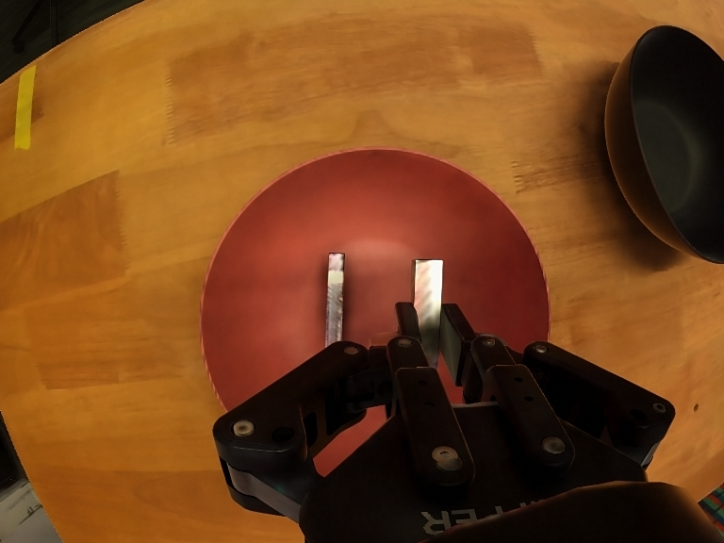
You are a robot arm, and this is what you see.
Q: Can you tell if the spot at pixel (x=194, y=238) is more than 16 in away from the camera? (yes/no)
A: no
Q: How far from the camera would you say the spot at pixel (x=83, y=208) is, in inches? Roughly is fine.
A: 9
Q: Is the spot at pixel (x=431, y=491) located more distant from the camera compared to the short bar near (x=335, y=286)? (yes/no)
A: no
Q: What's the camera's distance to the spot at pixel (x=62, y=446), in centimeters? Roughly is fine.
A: 23
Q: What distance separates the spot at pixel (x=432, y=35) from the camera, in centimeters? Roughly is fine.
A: 22
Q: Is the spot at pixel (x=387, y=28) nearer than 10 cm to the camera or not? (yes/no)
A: no
